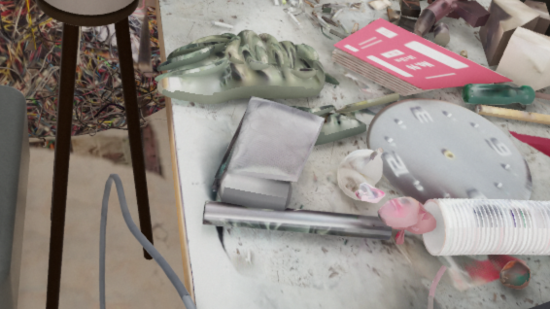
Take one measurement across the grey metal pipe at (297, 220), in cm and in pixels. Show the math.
True size ≈ 18.7 cm
Opposite edges: (203, 212), (391, 228)
Apparent size = sqrt((391 - 203)^2 + (228 - 212)^2) = 189 px
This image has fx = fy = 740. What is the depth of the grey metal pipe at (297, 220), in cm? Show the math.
Depth = focal length * true size / apparent size = 740 * 18.7 / 189 = 73.2 cm
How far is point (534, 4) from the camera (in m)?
1.074
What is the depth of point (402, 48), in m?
0.992
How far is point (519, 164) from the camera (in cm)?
86.9
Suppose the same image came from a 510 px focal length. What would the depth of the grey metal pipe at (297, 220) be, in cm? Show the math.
Depth = focal length * true size / apparent size = 510 * 18.7 / 189 = 50.5 cm
